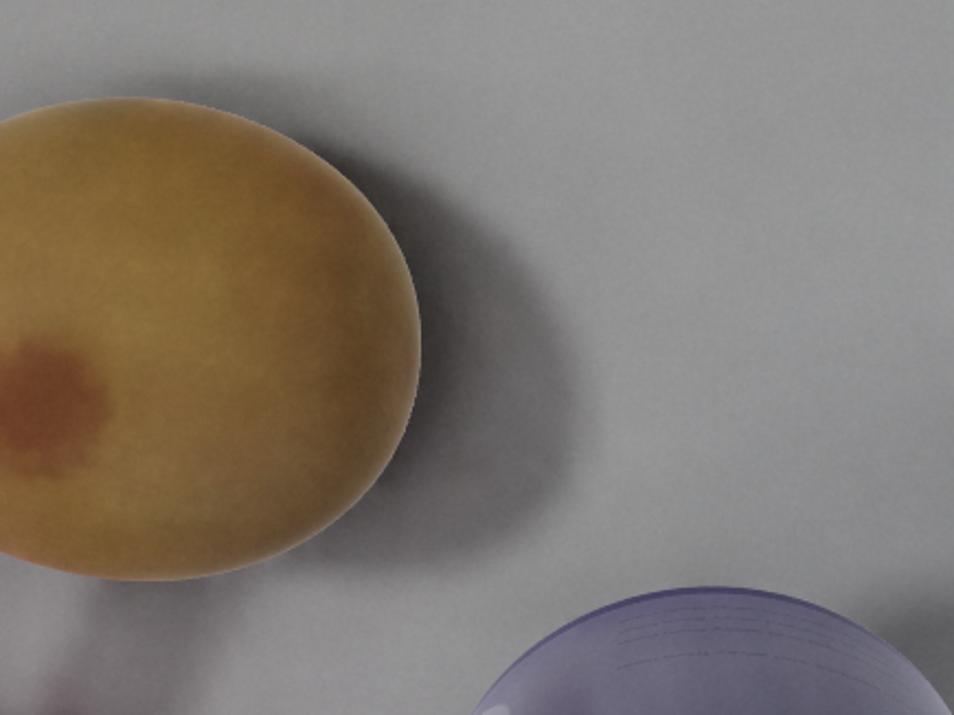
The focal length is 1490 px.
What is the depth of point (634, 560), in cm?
23.5
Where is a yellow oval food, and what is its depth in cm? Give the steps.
Pixel: (66, 365)
Edge pixels: (52, 567), (206, 106)
Apparent size = √((206 - 52)² + (567 - 106)²) = 486 px
Physical size ≈ 6.1 cm
Depth = focal length × physical size / apparent size = 1490 × 6.1 / 486 = 18.7 cm
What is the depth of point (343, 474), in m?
0.19
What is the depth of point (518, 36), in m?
0.22
